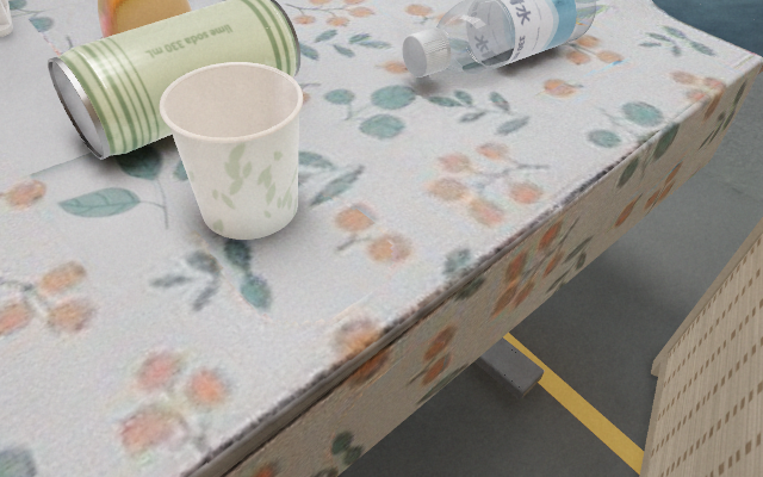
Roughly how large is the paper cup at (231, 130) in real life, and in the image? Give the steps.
Physical span: about 9.5 cm
Opposite edges: (231, 62), (231, 238)
Span in pixels = 238 - 62 = 176 px
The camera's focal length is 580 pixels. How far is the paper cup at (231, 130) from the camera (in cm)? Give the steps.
Distance = focal length * physical span / span in pixels = 580 * 9.5 / 176 = 31.3 cm
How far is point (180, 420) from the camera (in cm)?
24.5
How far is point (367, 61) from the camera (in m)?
0.460
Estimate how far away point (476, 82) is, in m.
0.442
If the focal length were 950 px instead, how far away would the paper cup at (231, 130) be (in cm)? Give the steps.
Distance = focal length * physical span / span in pixels = 950 * 9.5 / 176 = 51.3 cm
